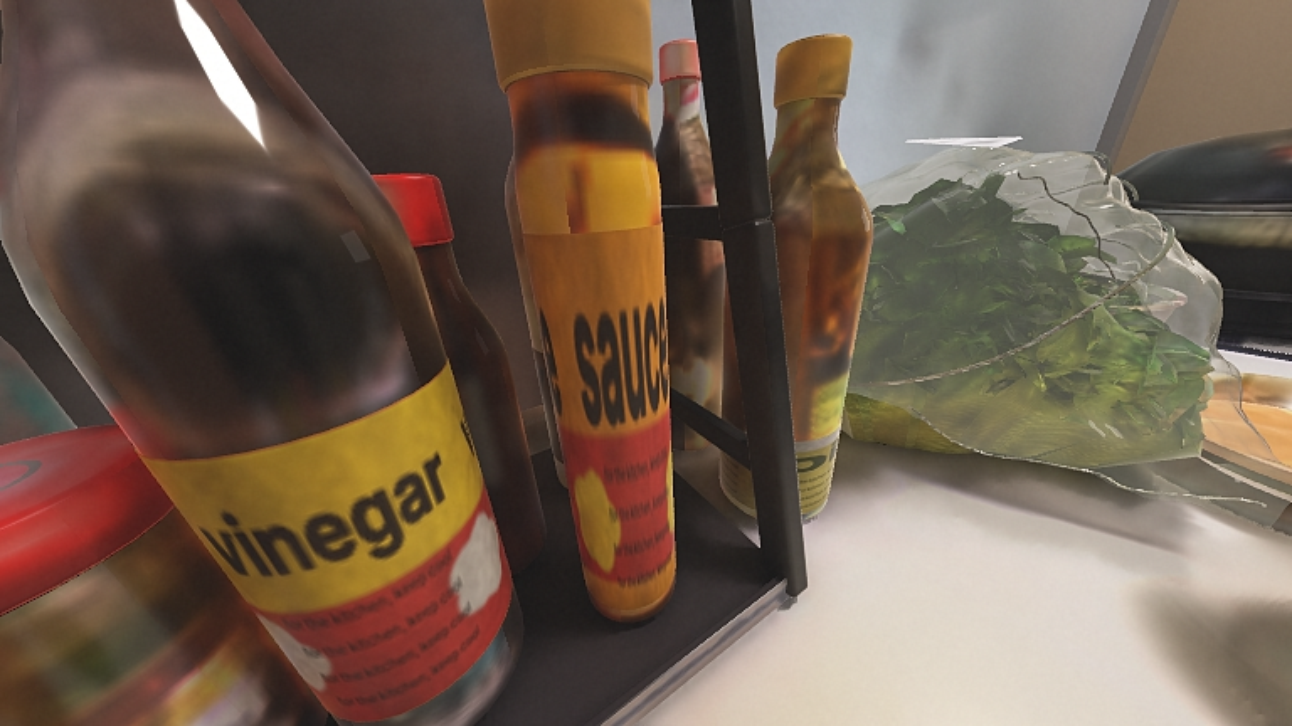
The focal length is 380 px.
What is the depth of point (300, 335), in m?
0.086
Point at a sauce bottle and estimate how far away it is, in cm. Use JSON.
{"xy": [584, 266], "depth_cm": 11.6}
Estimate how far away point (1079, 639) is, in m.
0.185
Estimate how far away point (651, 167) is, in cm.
11.8
